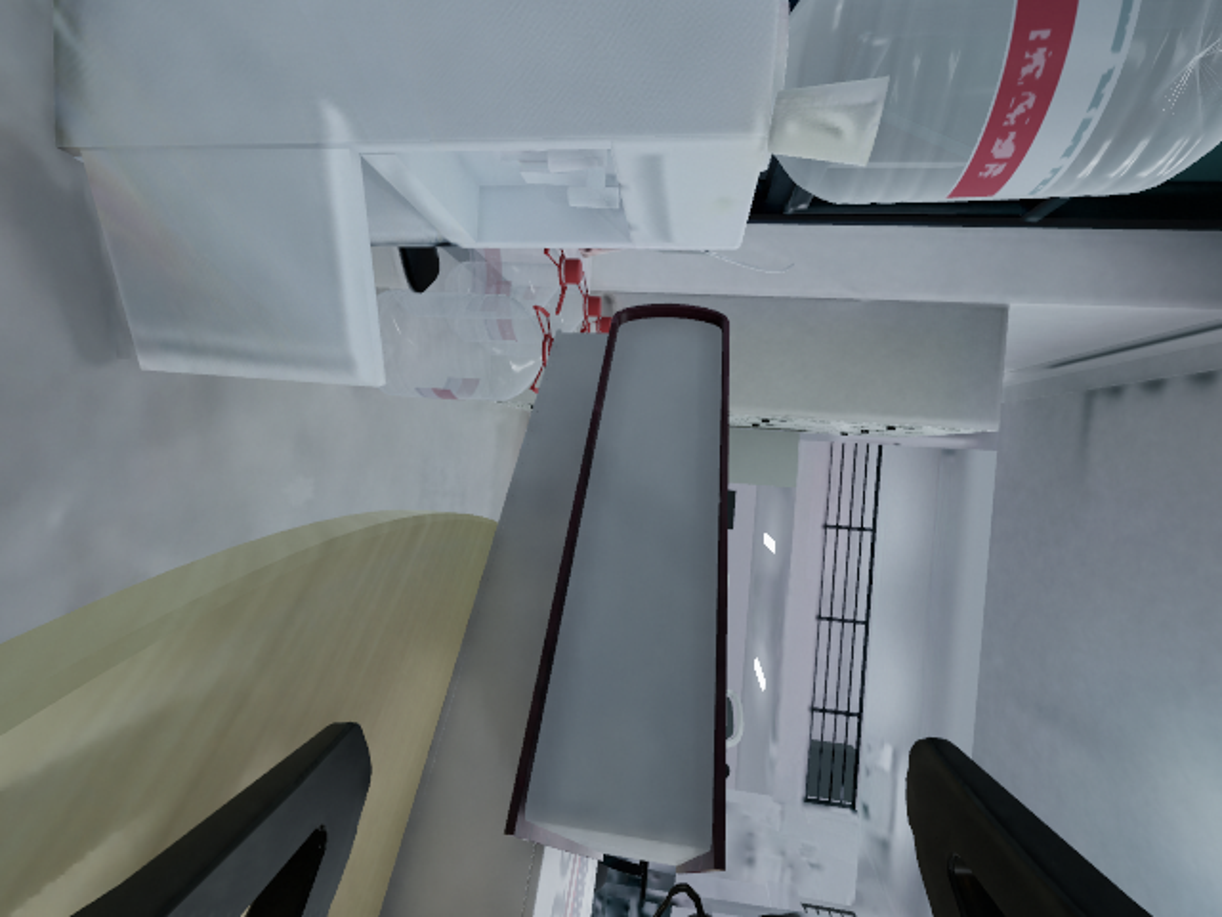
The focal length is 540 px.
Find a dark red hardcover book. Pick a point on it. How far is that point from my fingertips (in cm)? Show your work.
Where the fingertips would meet: at (630, 751), depth: about 9.4 cm
Dark red hardcover book: at (667, 404), depth: about 17.4 cm
Ahead = object depth - fingertip depth = 17.4 - 9.4 = 8.0 cm
Right of the fingertips: about 1.5 cm
Down from the fingertips: about -6.8 cm
Straight-line distance = sqrt(ahead^2 + right^2 + down^2) = sqrt(8.0^2 + 1.5^2 + (-6.8)^2) = 10.6 cm
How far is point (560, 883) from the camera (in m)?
0.171
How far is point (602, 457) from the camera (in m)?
0.163
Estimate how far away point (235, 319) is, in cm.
70.9
